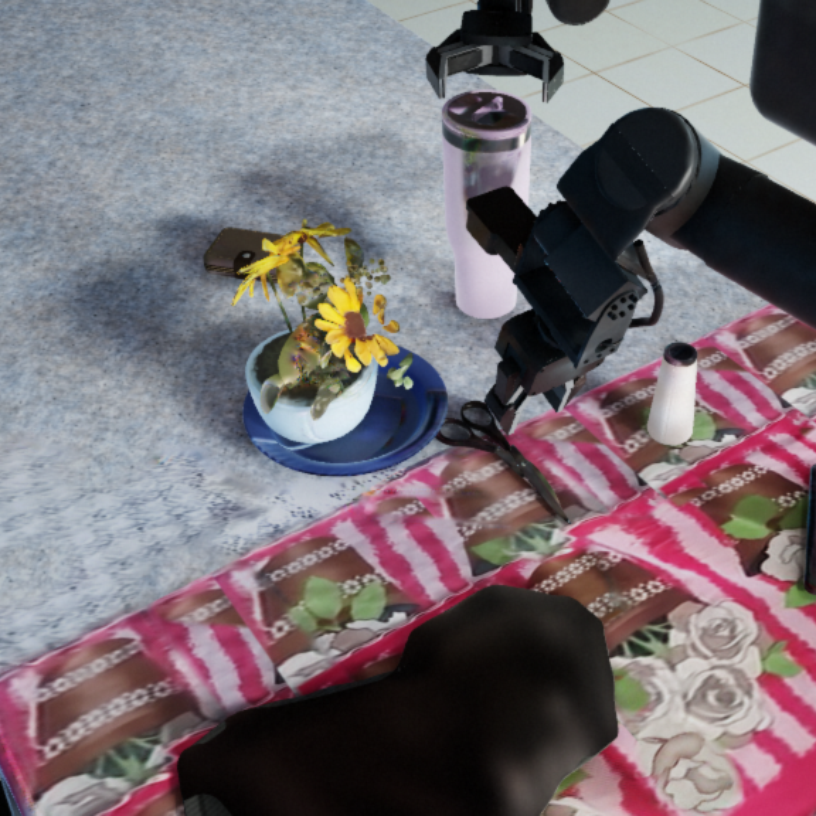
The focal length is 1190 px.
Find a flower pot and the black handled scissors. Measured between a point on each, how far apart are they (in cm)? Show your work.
Flower pot: at (322, 371), depth ≈ 111.5 cm
Black handled scissors: at (523, 469), depth ≈ 114.3 cm
Gap in the image plane ≈ 21.0 cm
Depth gap = 114.3 - 111.5 = 2.8 cm
Total distance = √(gap in the image plane² + depth gap²) = √(21.0² + 2.8²) = 21.2 cm
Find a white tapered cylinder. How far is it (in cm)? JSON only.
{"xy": [677, 427], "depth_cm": 116.1}
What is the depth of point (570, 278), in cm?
89.1
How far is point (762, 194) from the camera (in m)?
0.822
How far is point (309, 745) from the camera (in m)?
0.906
